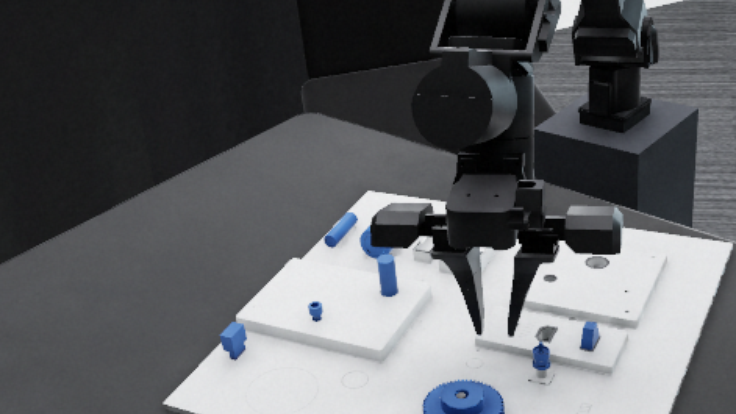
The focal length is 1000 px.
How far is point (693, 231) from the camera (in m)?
0.97
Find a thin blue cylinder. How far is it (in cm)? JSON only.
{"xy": [332, 242], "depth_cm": 102.6}
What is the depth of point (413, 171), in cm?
116.4
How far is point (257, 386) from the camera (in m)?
0.85
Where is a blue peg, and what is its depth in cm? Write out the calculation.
Location: (386, 261)
Endpoints: (385, 254), (389, 296)
Span in the image = sqrt((389 - 385)^2 + (296 - 254)^2) = 42 px
True span: about 4.0 cm
Distance = focal length * true span / span in the image = 1000 * 4.0 / 42 = 95.2 cm
